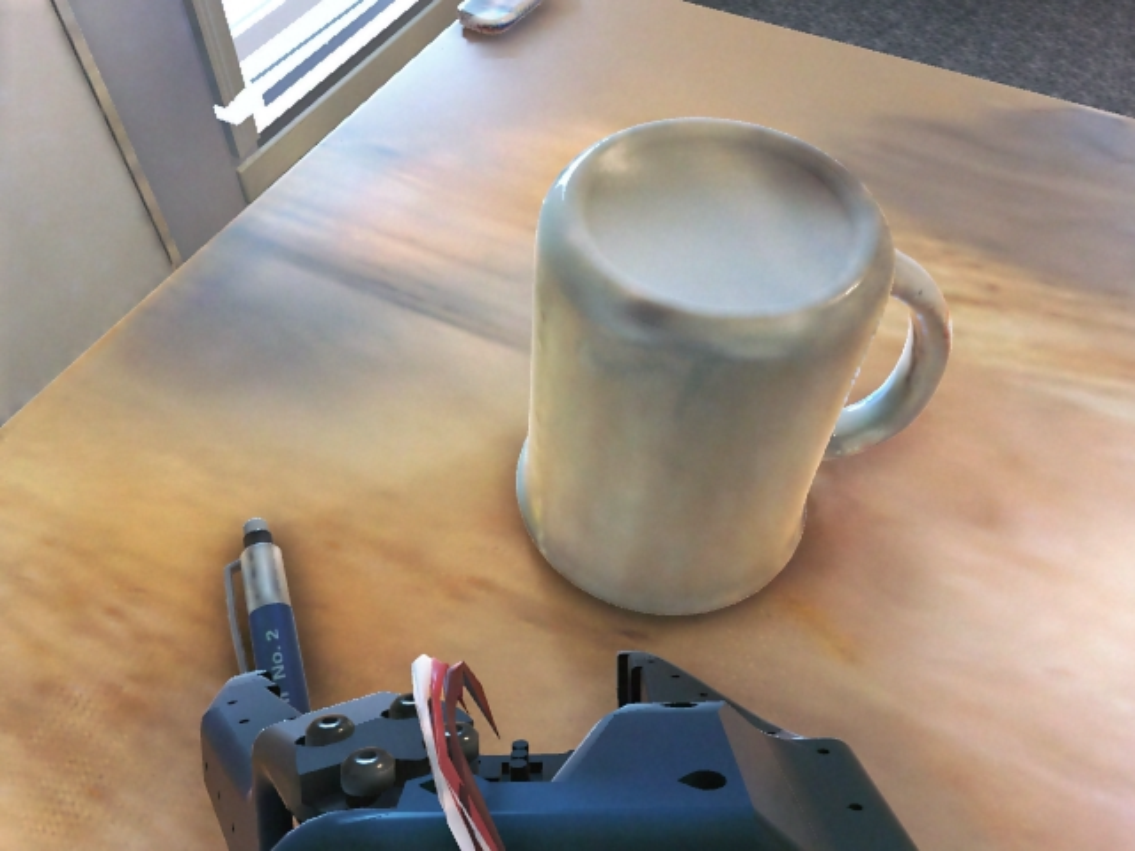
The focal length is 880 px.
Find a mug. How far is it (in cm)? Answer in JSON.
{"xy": [745, 307], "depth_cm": 15.7}
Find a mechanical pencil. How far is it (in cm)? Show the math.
Position in the image: (277, 608)
Edge pixels: (230, 625), (292, 613)
Size in pixels = sqrt((292 - 230)**2 + (625 - 613)**2) = 63 px
True size ~ 1.5 cm
Depth = focal length * true size / size in pixels = 880 * 1.5 / 63 = 21.0 cm
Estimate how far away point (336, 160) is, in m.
0.335
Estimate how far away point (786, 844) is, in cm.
7.9
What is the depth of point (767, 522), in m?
0.203
